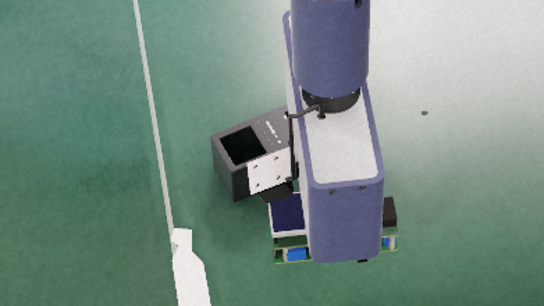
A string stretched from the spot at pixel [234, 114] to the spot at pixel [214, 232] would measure 12 cm.
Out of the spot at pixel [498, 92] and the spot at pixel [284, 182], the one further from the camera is the spot at pixel [498, 92].
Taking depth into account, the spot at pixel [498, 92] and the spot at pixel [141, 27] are 32 cm apart.
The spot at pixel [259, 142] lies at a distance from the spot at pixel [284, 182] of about 19 cm.
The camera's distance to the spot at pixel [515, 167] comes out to 101 cm.
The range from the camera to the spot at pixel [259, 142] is 102 cm.
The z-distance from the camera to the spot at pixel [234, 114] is 104 cm.
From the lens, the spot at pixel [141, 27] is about 110 cm away.
